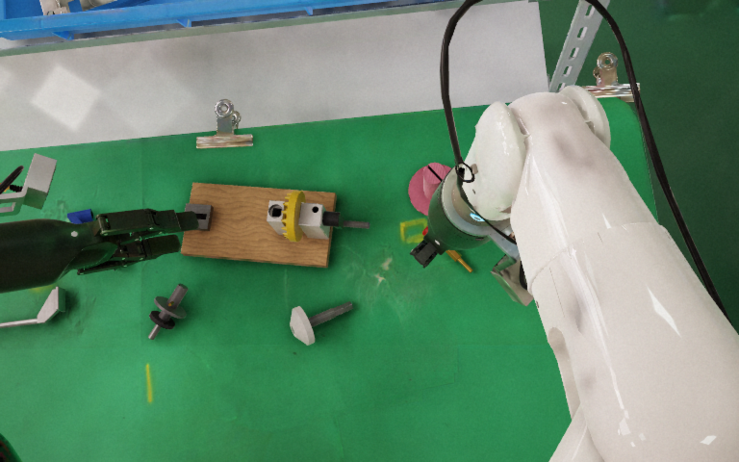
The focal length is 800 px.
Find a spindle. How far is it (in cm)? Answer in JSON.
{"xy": [161, 321], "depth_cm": 97.8}
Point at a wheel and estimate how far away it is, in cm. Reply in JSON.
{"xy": [293, 235], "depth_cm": 94.3}
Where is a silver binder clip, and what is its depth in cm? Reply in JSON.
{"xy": [229, 125], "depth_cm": 106.6}
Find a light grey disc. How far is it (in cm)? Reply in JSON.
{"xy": [305, 325], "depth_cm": 94.3}
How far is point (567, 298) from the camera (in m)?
0.443
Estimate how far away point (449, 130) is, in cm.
51.4
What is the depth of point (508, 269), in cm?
77.4
